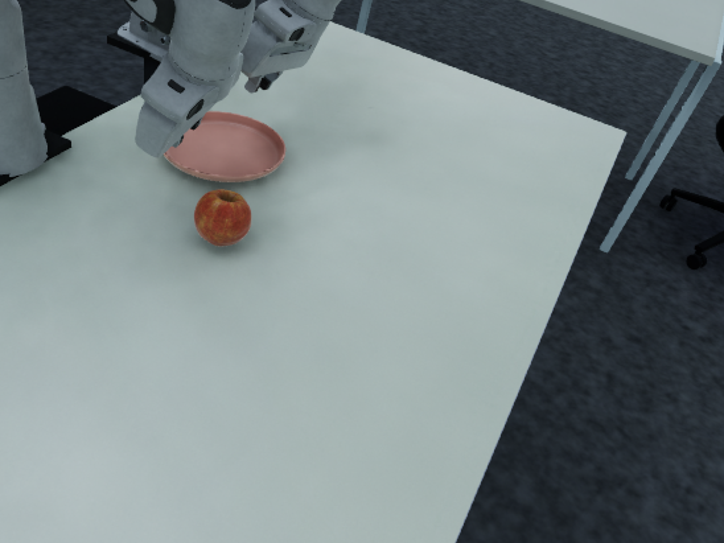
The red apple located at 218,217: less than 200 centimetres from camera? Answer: yes
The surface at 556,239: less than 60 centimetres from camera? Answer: no
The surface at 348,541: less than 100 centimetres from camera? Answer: yes
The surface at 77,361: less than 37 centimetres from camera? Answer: no
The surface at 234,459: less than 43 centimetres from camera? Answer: no
